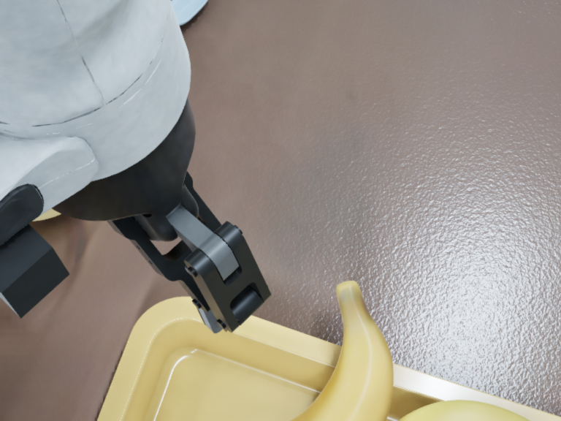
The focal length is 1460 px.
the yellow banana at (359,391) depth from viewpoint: 819 mm
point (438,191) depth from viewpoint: 943 mm
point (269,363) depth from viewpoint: 873 mm
